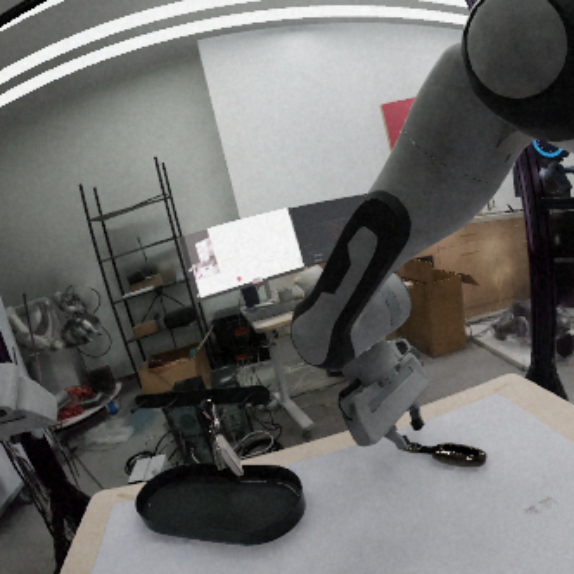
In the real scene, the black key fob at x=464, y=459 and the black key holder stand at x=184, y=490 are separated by 0.479 meters, point to point.
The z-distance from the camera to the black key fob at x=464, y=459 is 0.473 meters.
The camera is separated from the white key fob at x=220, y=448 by 0.473 meters.
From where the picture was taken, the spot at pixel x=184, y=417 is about 1.633 meters away.
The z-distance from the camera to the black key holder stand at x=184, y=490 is 0.566 meters.
